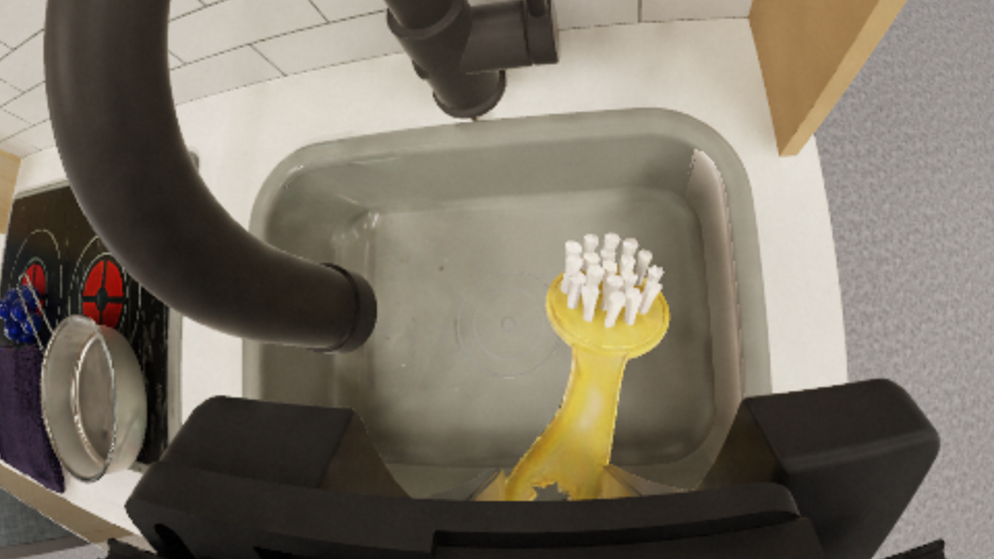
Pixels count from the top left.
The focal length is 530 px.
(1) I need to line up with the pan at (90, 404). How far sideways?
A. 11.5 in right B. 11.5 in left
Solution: B.
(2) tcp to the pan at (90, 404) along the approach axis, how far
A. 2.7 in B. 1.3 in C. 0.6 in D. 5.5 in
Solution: A.
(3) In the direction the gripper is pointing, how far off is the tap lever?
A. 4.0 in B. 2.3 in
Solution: A.
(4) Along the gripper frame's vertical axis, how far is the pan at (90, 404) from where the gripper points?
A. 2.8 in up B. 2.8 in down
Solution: B.
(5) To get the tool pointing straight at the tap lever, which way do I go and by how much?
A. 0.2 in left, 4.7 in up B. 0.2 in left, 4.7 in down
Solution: A.
